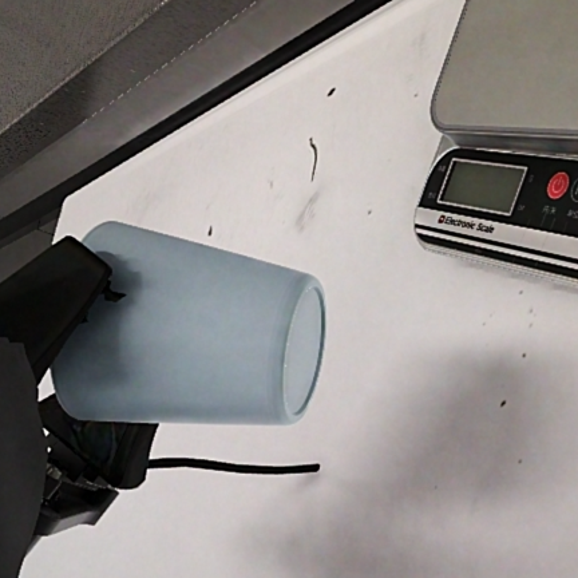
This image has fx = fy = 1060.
Q1. How far must the end effector move forward until its tips are level with the silver electronic scale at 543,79 in metres? Number only.
A1. 0.295

Q2. Report the distance the light blue cup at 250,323 lies ahead of the fingertips along the gripper's heading. Report lengths in metres. Number only.
A2. 0.168

Q3. fingertips—the spot at 167,386 distance in metres? Number only.
A3. 0.248

Q4. how far left or right do the fingers have to go to be in line with the silver electronic scale
Report lengths in metres.
A4. 0.058 to the right

Q5. Suppose you drive the end effector forward by 0.4 m. Would you still come up short of the spot at 543,98? Answer yes or no.
A5. No.

Q6. How far must the arm move sideways so the gripper is aligned with the light blue cup in metres?
A6. 0.053 to the left

